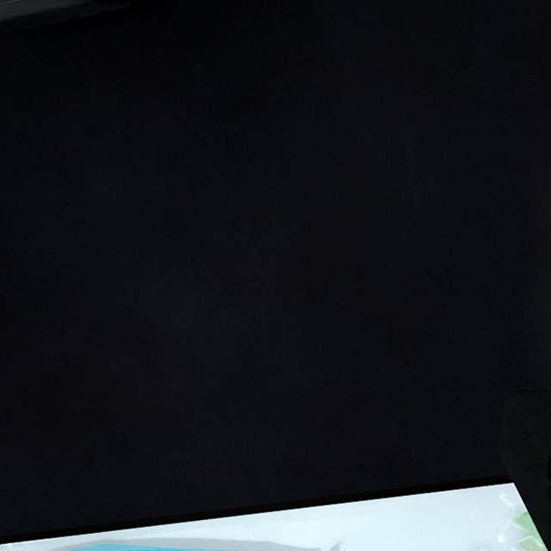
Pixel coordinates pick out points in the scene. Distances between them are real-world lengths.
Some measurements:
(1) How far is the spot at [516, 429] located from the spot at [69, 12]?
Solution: ~85.8 centimetres.
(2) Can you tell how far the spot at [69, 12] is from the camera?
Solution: ~72.0 centimetres.
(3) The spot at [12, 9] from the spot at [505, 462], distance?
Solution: ~78.4 centimetres.
